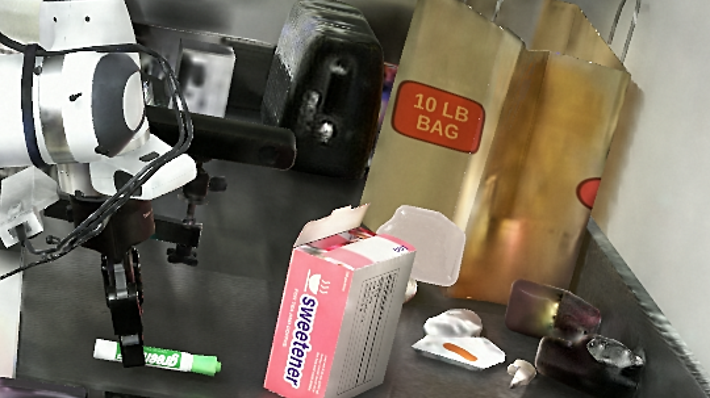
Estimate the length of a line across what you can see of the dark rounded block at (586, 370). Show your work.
Actual size ≈ 6.4 cm
Endpoints: (577, 391), (602, 336)
Size in the image = √((602 − 577)² + (391 − 336)²) = 60 px
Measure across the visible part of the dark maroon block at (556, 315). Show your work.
Actual size ≈ 10.5 cm
Endpoints: (507, 303), (599, 326)
Size in the image = √((599 − 507)² + (326 − 303)²) = 95 px
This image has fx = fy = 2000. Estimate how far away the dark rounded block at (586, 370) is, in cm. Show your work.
Distance from the camera = focal length × actual size / size in the image = 2000 × 6.4 / 60 = 213.3 cm
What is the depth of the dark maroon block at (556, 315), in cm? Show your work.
Distance from the camera = focal length × actual size / size in the image = 2000 × 10.5 / 95 = 221.1 cm
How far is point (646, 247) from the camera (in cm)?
217.4
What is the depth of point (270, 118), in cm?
274.6
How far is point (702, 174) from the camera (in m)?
2.04
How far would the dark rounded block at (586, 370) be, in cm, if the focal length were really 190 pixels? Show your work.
Distance from the camera = focal length × actual size / size in the image = 190 × 6.4 / 60 = 20.3 cm
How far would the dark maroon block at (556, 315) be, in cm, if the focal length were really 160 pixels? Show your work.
Distance from the camera = focal length × actual size / size in the image = 160 × 10.5 / 95 = 17.7 cm
